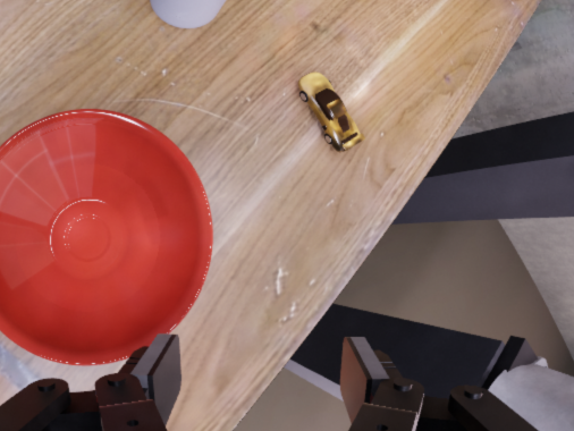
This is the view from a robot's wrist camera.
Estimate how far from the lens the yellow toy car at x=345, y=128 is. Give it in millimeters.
Around 388 millimeters.
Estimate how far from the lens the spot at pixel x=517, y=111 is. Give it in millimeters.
Around 1300 millimeters.
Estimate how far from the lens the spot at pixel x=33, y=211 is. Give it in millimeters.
Around 275 millimeters.
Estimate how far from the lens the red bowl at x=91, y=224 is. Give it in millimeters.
Around 303 millimeters.
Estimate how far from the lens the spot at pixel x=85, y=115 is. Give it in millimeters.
Around 262 millimeters.
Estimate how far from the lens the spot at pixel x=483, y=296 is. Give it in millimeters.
Around 1696 millimeters.
